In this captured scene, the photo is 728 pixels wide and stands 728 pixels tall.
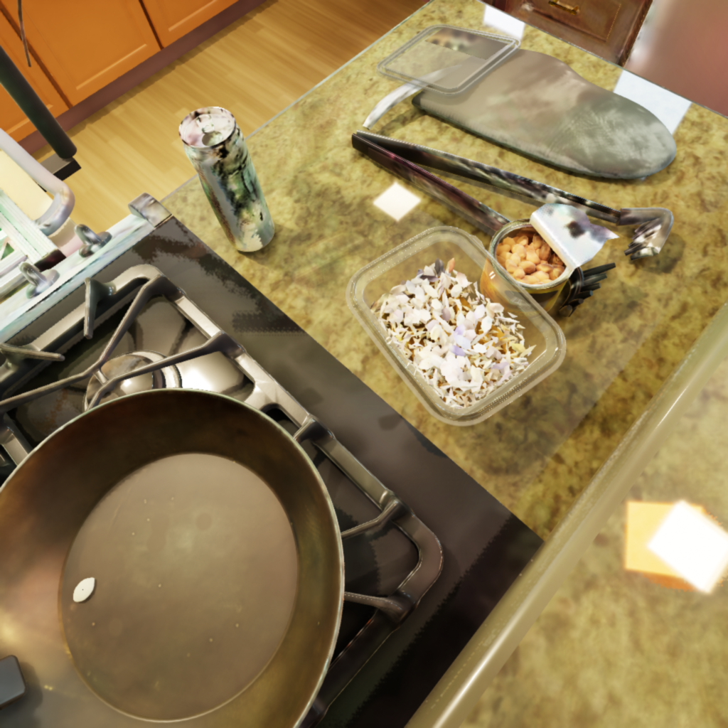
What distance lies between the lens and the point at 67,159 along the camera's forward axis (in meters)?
0.801

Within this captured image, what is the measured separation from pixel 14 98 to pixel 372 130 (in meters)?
0.523

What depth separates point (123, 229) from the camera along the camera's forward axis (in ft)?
2.033

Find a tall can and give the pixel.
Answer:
[220,150]

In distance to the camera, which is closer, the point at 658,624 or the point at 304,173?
the point at 658,624

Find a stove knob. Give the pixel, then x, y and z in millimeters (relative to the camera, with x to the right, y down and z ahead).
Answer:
(89, 241), at (-339, -151, 597)

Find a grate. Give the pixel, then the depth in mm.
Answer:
(271, 393), 467 mm

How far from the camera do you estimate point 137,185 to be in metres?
1.874

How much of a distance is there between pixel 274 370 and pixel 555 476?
294 millimetres

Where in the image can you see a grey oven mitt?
(582, 130)

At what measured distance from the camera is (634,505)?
10.77 inches

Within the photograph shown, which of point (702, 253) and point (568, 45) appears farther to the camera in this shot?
point (568, 45)

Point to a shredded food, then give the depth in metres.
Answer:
[431, 338], 0.461 metres

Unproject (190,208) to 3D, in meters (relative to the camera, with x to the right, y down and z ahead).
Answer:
(-0.217, -0.195, 0.608)

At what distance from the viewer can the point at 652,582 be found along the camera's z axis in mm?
257

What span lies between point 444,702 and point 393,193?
1.709ft

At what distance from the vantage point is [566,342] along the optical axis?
503 mm

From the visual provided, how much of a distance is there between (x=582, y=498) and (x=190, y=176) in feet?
6.410

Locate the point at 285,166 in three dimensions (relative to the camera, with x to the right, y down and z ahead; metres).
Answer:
(-0.102, -0.257, 0.627)

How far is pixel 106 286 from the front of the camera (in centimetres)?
52.7

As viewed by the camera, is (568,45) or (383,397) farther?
(568,45)

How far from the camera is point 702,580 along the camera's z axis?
0.256 meters
